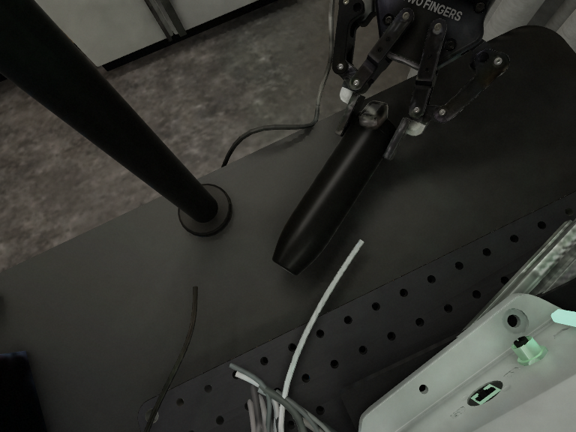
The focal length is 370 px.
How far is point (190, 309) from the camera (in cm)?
33.1
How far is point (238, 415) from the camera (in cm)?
29.0
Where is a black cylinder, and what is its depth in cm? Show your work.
Pixel: (373, 139)
Opposite edges: (284, 268), (387, 109)
Apparent size = √((387 − 284)² + (268 − 109)²) = 189 px
True size ≈ 15.0 cm
Depth = focal length × true size ÷ apparent size = 370 × 15.0 ÷ 189 = 29.4 cm
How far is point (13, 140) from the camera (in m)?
1.495
